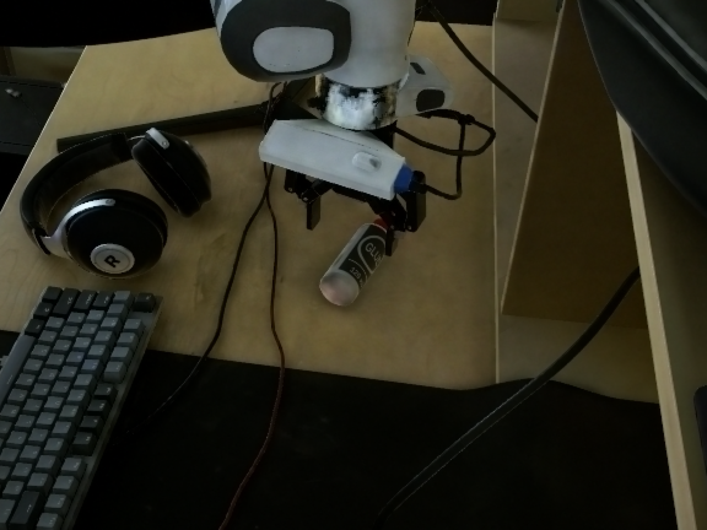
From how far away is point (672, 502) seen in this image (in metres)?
0.907

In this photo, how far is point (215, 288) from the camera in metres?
1.110

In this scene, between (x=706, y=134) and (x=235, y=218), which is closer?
(x=706, y=134)

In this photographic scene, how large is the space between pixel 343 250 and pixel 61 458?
1.220 ft

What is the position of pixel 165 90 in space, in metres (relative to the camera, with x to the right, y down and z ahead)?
(-0.255, -0.237, 1.381)

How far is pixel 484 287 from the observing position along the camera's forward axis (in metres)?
1.123

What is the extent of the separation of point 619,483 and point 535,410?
0.099m

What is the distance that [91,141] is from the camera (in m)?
1.213

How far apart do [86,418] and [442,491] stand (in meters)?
0.330

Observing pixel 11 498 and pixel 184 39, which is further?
pixel 184 39

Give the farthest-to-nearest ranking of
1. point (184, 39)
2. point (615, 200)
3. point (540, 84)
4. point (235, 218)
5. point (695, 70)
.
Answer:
point (184, 39) → point (540, 84) → point (235, 218) → point (615, 200) → point (695, 70)

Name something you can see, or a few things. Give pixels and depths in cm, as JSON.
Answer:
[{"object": "glue bottle", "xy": [351, 269], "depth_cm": 108.1}, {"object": "dark cable", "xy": [522, 104], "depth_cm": 105.1}, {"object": "headphones", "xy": [109, 228], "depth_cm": 104.9}]

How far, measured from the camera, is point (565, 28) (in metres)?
0.836

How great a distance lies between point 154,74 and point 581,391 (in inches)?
29.77

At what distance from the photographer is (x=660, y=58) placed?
0.438 metres

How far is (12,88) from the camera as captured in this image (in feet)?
6.169

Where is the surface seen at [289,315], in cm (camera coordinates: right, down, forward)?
(-6.8, 5.4, 108.4)

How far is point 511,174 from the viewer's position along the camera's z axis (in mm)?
1240
